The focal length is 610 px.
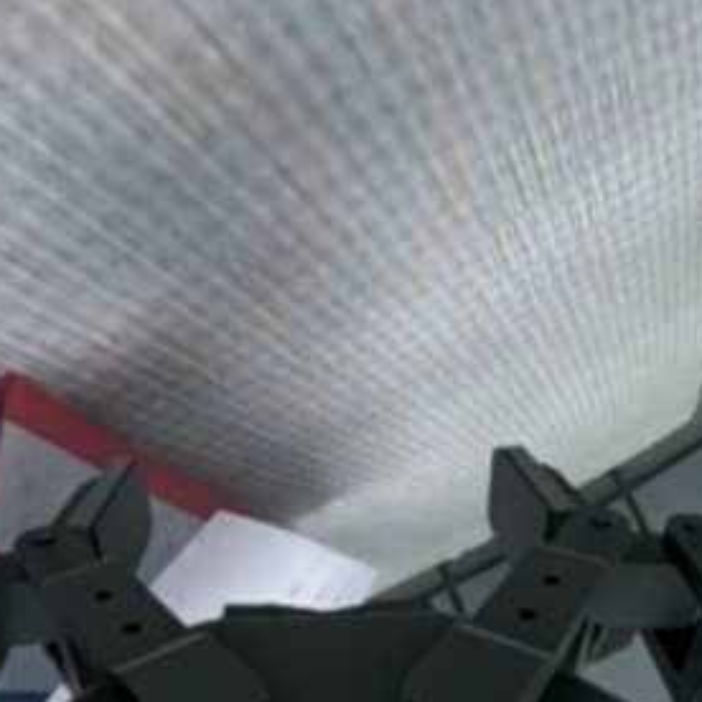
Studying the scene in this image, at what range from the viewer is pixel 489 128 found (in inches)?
6.48

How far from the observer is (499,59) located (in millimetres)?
146

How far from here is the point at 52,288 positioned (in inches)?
5.89

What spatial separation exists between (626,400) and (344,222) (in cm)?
33.2

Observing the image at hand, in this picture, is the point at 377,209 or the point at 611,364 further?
the point at 611,364

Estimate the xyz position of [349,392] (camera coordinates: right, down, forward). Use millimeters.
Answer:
(-1, 18, 256)

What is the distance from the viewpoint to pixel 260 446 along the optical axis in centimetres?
26.5

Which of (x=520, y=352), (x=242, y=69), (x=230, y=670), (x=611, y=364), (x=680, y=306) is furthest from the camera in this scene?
(x=611, y=364)

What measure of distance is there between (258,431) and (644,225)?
18.9cm

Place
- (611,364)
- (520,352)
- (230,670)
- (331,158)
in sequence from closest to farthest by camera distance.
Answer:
(230,670) → (331,158) → (520,352) → (611,364)

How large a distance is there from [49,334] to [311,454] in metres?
0.16

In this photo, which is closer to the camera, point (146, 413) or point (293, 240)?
point (293, 240)

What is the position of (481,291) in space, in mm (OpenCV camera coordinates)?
(51, -23, 231)

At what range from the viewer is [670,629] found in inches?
3.79

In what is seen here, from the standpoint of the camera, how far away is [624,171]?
203mm

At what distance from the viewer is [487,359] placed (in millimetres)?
280

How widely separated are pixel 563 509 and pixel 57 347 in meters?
0.14

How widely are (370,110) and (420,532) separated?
41.3 cm

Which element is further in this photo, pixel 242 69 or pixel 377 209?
pixel 377 209

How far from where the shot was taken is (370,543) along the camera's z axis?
46.3 centimetres

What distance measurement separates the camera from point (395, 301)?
21.5 cm

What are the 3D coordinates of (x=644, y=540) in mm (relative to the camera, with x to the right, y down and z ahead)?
(57, 35, 103)

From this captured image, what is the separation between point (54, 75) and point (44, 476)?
12.0 cm
